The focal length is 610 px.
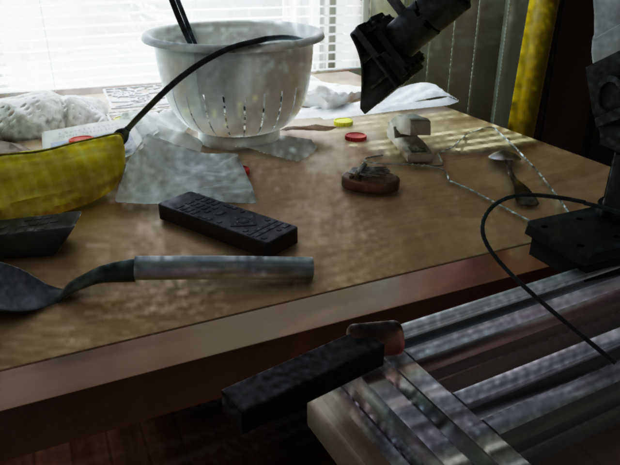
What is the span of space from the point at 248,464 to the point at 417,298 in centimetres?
87.9

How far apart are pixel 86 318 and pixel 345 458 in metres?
0.25

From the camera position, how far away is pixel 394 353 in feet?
1.25

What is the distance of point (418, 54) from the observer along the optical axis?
897 mm

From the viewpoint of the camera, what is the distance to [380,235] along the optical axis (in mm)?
640

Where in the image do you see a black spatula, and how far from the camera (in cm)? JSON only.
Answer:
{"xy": [28, 296], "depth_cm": 52.0}

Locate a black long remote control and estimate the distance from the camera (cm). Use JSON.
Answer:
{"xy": [190, 204], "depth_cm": 66.5}

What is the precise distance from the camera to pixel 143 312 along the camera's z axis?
506 mm

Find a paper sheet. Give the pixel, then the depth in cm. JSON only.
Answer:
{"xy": [197, 175], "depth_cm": 76.8}

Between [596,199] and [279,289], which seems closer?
[279,289]

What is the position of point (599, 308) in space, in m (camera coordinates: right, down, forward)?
(0.220, 0.057, 0.462)

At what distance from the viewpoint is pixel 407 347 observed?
41.4 centimetres

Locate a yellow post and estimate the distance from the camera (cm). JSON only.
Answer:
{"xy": [536, 52], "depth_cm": 137.9}

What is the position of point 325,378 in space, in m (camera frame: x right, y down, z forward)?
(0.009, 0.083, 0.345)

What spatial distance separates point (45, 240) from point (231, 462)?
0.88 meters

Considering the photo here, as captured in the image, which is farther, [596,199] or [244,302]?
[596,199]

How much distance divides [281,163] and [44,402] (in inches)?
17.97

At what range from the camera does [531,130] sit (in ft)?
4.80

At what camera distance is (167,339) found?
48.7 centimetres

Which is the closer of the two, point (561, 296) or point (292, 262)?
point (561, 296)

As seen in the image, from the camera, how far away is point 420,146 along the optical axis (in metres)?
0.87

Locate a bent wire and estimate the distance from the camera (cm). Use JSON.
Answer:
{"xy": [487, 198], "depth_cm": 72.1}
